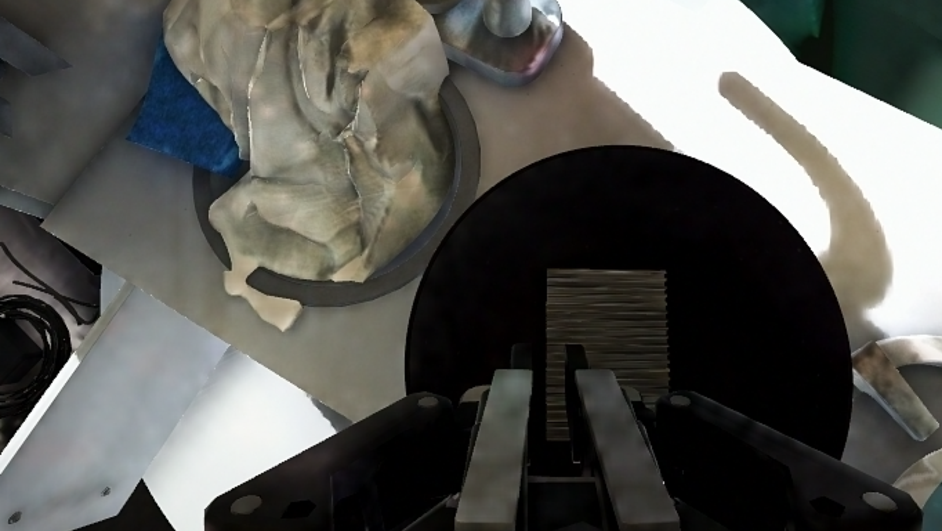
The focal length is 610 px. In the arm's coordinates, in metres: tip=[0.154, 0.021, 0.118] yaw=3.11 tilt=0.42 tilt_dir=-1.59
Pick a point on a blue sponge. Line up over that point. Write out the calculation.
Blue sponge: pixel (170, 127)
Spot straight below the gripper: (544, 374)
Offset right in the picture ≈ -0.204 m
Offset up in the picture ≈ 0.132 m
Picture right, in the arm's axes = (cos(yaw), sin(yaw)) = (cos(3.11), sin(3.11)) = (-1.000, 0.032)
Picture up, in the arm's axes = (-sin(yaw), cos(yaw)) = (-0.032, -1.000)
Move = offset right · picture right + offset up · picture up = -0.204 · (-1.000, 0.032) + 0.132 · (-0.032, -1.000) = (0.200, -0.139) m
Goal = tip + move = (0.154, 0.021) + (0.200, -0.139) = (0.354, -0.118) m
Length of the move = √(0.200² + (-0.139)²) = 0.244 m
Lined up already (within 0.02 m)? 0.244 ≥ 0.02, so no
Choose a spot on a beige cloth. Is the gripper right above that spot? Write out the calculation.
Beige cloth: pixel (272, 69)
Spot straight below the gripper: (544, 374)
Offset right in the picture ≈ -0.131 m
Offset up in the picture ≈ 0.142 m
Picture right, in the arm's axes = (cos(yaw), sin(yaw)) = (cos(3.11), sin(3.11)) = (-1.000, 0.032)
Picture up, in the arm's axes = (-sin(yaw), cos(yaw)) = (-0.032, -1.000)
Move = offset right · picture right + offset up · picture up = -0.131 · (-1.000, 0.032) + 0.142 · (-0.032, -1.000) = (0.126, -0.146) m
Goal = tip + move = (0.154, 0.021) + (0.126, -0.146) = (0.280, -0.125) m
Length of the move = √(0.126² + (-0.146)²) = 0.193 m
Lined up (within 0.02 m)? 0.193 ≥ 0.02, so no
